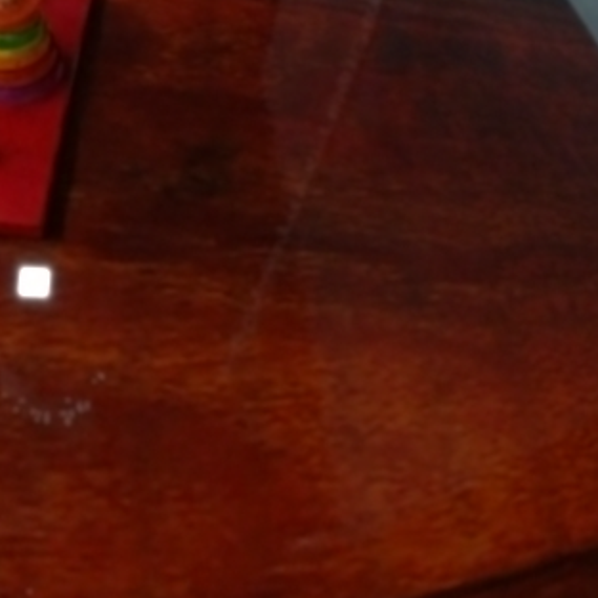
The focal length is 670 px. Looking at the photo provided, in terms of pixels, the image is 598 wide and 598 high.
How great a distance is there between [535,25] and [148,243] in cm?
33.9

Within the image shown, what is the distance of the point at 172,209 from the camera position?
0.288m

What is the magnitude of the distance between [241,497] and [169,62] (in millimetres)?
224

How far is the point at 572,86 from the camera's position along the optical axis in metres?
0.414

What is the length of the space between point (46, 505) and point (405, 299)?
0.171 m

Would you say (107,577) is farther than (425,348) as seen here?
No

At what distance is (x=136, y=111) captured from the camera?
310 mm

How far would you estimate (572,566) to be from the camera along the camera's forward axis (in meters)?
0.254

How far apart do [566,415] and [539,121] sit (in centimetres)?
18.9

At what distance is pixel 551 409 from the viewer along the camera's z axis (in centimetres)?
28.8

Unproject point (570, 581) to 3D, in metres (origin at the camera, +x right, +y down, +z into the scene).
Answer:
(0.113, 0.121, 0.250)

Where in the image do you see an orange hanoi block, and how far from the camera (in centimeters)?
(10, 25), 25.1 centimeters

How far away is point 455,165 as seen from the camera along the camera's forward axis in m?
0.347

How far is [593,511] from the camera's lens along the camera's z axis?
0.268m

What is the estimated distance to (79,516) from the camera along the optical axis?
218 millimetres

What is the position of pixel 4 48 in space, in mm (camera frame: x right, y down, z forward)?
(-130, -108, 260)
